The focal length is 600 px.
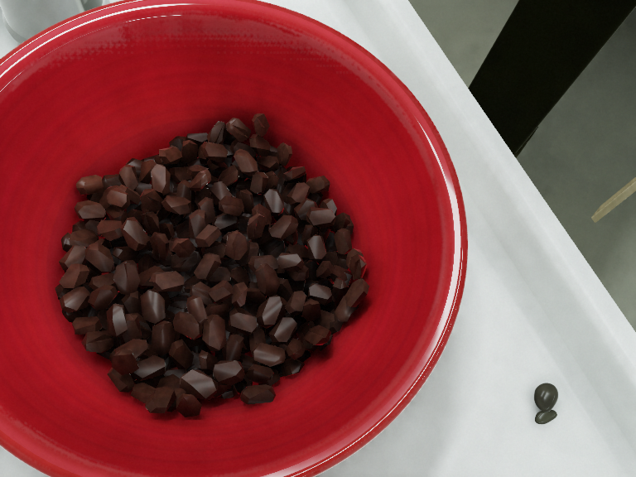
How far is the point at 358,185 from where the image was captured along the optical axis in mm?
222

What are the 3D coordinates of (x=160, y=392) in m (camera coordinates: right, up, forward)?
(-0.049, -0.047, 0.184)

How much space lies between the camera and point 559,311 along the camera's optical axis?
0.226 metres

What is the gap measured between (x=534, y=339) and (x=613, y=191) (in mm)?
1023

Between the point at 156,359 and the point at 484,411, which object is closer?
the point at 156,359

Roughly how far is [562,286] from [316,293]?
92 mm

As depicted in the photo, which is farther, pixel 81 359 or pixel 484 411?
pixel 484 411

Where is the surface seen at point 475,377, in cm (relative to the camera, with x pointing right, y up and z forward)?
(5.9, -5.2, 22.5)

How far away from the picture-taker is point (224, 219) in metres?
0.222

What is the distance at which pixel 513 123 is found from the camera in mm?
549

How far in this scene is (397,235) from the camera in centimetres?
20.6

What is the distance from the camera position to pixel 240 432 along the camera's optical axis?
0.176 meters

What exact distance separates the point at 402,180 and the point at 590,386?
10.6cm

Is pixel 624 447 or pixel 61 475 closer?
pixel 61 475

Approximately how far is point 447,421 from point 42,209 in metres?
0.162

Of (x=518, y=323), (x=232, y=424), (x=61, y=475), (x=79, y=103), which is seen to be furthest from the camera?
(x=518, y=323)

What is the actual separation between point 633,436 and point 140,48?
0.732ft

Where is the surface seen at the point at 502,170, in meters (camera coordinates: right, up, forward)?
(0.072, 0.027, 0.232)

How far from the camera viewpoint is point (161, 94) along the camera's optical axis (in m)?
0.222

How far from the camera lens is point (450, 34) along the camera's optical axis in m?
1.225

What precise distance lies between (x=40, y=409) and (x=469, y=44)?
1.214m

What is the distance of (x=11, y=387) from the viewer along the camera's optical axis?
0.523 feet

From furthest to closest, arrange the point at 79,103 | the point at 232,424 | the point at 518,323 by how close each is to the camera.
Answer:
the point at 518,323
the point at 79,103
the point at 232,424
